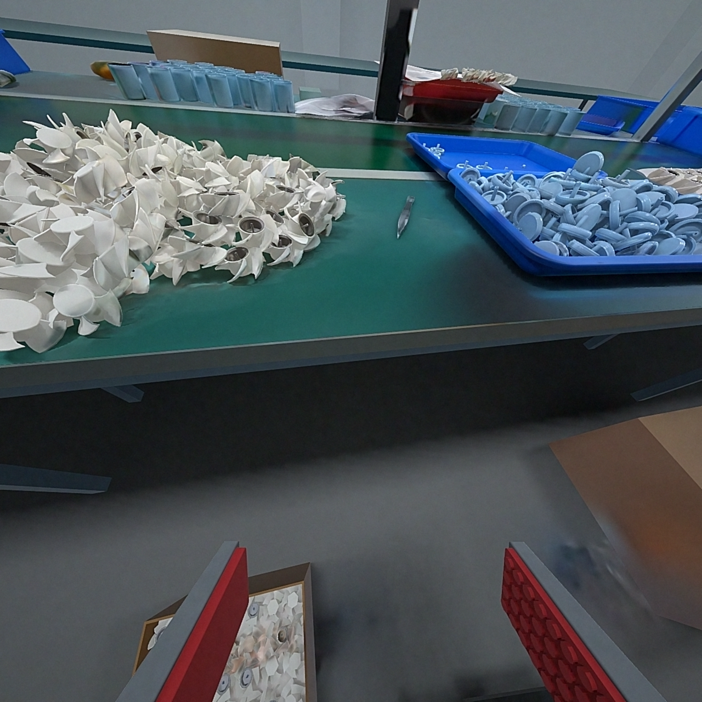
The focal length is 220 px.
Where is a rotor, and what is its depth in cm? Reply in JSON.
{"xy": [316, 196], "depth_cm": 23.2}
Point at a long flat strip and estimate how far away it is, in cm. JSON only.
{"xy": [407, 174], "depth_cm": 41.3}
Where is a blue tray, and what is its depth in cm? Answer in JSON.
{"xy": [658, 264], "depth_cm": 23.3}
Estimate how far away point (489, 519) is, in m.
0.73
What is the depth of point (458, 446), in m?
0.86
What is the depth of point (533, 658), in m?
0.06
